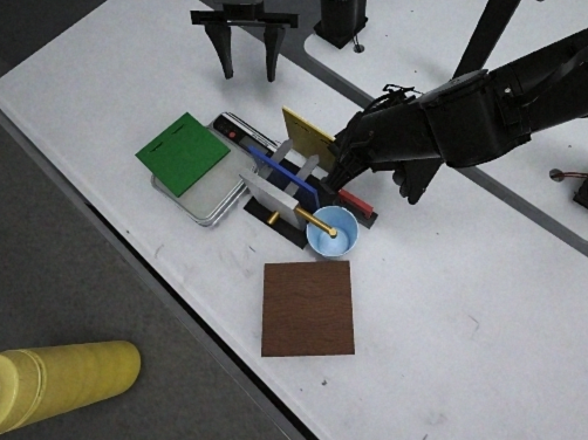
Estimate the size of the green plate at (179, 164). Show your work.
Actual span: about 11.9 cm
Edge pixels: (156, 176), (208, 130)
Span in pixels = sqrt((208 - 156)^2 + (176 - 130)^2) = 69 px
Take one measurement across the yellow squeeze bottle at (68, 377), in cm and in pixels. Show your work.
Actual span: about 6.5 cm
Edge pixels: (58, 346), (78, 407)
Span in pixels = sqrt((78 - 58)^2 + (407 - 346)^2) = 64 px
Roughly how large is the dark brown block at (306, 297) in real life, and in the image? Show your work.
Actual span: about 12.9 cm
Edge pixels: (305, 262), (308, 355)
Span in pixels = sqrt((308 - 305)^2 + (355 - 262)^2) = 93 px
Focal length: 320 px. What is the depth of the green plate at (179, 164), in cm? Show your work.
Depth = focal length * actual span / span in pixels = 320 * 11.9 / 69 = 55.2 cm
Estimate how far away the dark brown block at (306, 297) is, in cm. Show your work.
Depth = focal length * actual span / span in pixels = 320 * 12.9 / 93 = 44.4 cm
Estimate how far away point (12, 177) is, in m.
0.493
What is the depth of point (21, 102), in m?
0.662
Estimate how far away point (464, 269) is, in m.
0.507
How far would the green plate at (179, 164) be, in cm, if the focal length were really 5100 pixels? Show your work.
Depth = focal length * actual span / span in pixels = 5100 * 11.9 / 69 = 879.6 cm
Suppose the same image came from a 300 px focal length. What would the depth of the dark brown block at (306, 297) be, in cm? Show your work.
Depth = focal length * actual span / span in pixels = 300 * 12.9 / 93 = 41.6 cm
